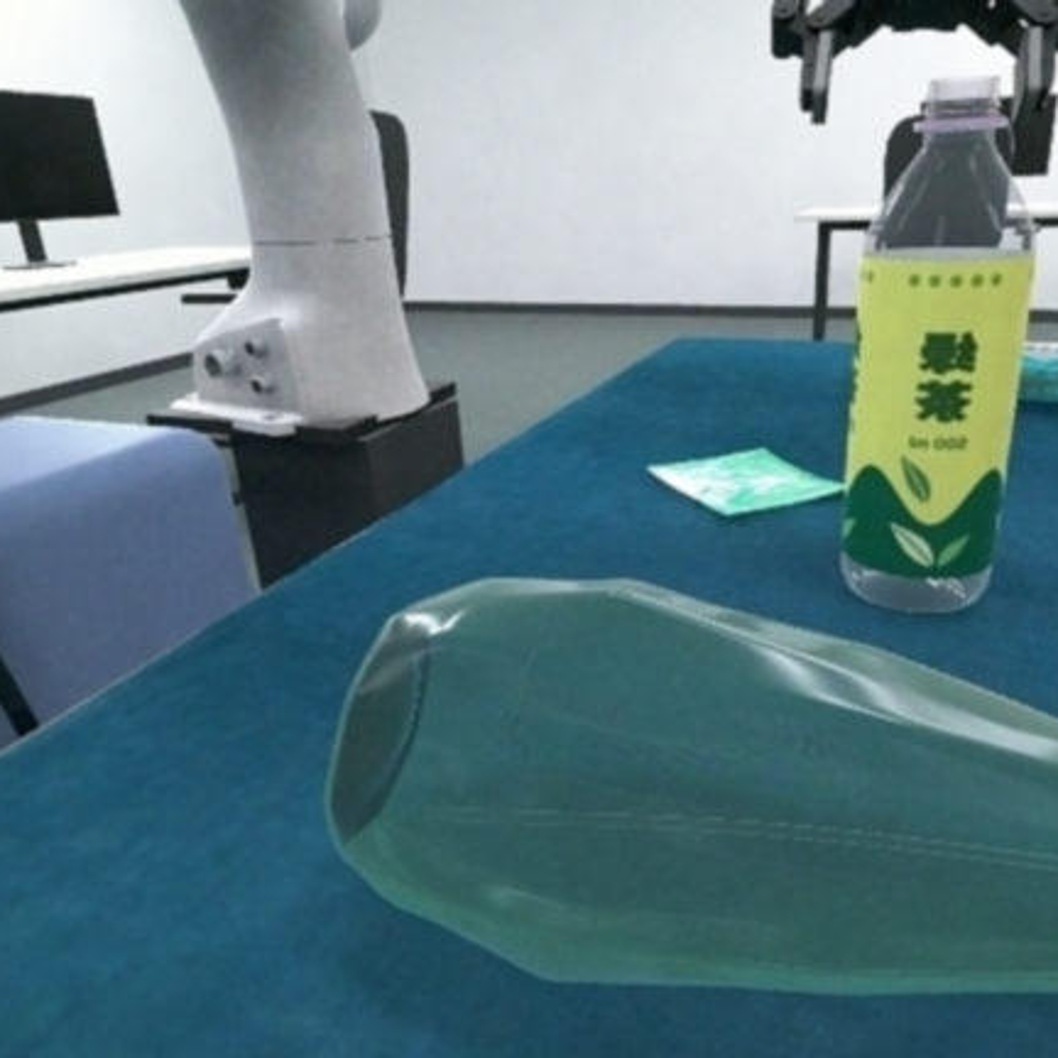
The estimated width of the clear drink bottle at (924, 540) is 65 mm.
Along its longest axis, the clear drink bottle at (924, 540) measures 210 mm.
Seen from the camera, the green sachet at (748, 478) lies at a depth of 545 mm.
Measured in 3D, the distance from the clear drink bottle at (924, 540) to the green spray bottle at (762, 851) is 228 mm.
